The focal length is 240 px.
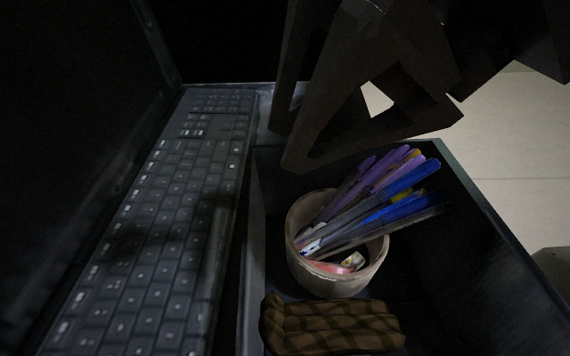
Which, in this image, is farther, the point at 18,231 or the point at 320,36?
the point at 320,36

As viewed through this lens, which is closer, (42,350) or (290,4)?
(290,4)

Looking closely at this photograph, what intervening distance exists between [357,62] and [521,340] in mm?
165

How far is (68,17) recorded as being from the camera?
0.750ft

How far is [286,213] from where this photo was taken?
0.266m

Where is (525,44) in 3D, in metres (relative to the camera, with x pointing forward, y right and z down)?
(0.075, 0.076, -0.042)

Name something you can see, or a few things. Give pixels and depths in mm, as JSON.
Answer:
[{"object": "blue capped pen", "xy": [392, 191], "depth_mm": 186}, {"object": "black keyboard", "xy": [180, 205], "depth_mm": 266}, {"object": "dark writing utensil", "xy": [409, 222], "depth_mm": 181}, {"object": "blue pens", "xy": [435, 200], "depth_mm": 178}, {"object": "pen cup", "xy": [378, 248], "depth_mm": 201}]

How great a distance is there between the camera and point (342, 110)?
41.0 centimetres

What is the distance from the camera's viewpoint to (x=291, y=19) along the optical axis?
0.360 feet

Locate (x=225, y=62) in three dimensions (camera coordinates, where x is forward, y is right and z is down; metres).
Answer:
(0.463, -0.115, -0.224)

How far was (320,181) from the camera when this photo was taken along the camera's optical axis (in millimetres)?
226

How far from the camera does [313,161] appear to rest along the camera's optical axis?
125mm

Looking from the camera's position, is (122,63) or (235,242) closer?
(235,242)

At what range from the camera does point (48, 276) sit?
0.679 feet

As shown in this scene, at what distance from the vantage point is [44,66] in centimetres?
20.6

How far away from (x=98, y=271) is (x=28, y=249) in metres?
0.053

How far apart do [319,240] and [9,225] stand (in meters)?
0.241

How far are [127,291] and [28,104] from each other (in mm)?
174
